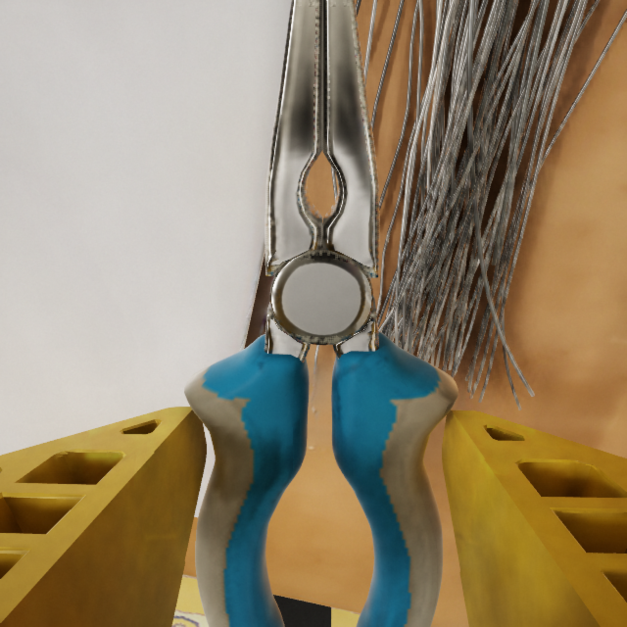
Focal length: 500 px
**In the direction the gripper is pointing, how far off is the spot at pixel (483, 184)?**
about 5.2 cm

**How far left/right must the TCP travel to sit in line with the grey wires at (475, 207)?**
right 3.6 cm

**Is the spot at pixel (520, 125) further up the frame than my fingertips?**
yes

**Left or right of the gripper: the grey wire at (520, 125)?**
right

